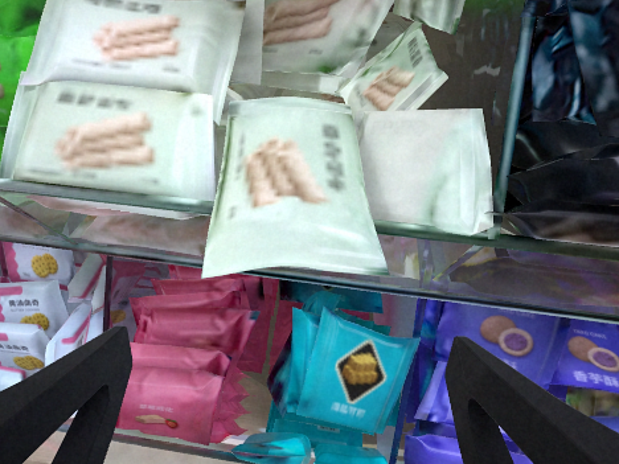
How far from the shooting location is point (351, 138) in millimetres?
175

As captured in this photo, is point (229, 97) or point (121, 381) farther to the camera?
point (229, 97)

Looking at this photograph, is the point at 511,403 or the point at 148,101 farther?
the point at 148,101

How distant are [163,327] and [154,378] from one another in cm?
3.6

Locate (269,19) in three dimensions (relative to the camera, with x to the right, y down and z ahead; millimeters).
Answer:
(-21, -112, 224)

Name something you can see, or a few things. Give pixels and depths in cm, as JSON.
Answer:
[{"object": "pale green snack packet", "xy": [282, 221], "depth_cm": 14.6}, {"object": "teal wafer packet", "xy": [337, 393], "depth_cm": 26.5}, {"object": "pink snack packet", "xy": [152, 394], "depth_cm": 27.3}]

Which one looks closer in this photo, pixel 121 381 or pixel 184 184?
pixel 121 381

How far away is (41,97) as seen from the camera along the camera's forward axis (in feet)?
0.57

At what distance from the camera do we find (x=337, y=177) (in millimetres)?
163

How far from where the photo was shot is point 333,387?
0.26 m

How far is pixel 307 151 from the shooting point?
168 millimetres

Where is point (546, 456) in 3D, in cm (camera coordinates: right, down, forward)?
(3.9, 3.7, 7.5)

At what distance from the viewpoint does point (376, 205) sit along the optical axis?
17.6 centimetres

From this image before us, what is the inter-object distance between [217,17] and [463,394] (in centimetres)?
17.1

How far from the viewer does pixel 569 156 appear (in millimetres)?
142

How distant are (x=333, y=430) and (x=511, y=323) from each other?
0.16 m

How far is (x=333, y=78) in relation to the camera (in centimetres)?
24.3

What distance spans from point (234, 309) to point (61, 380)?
8.75 inches
